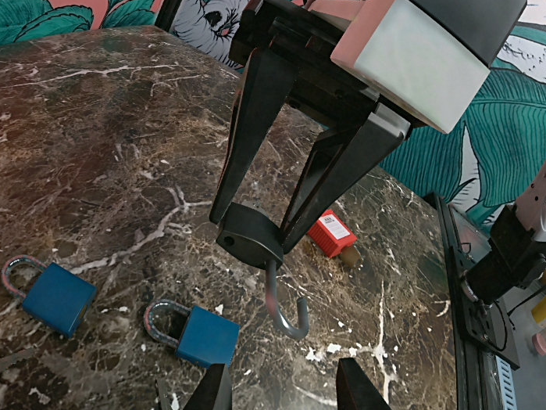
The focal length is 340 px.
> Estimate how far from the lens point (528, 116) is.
roughly 54.2 cm
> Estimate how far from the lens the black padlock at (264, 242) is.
roughly 14.9 cm
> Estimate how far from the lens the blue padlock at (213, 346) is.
roughly 19.6 cm
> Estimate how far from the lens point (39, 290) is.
roughly 16.1 cm
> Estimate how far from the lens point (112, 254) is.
roughly 22.3 cm
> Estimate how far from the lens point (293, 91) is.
roughly 17.6 cm
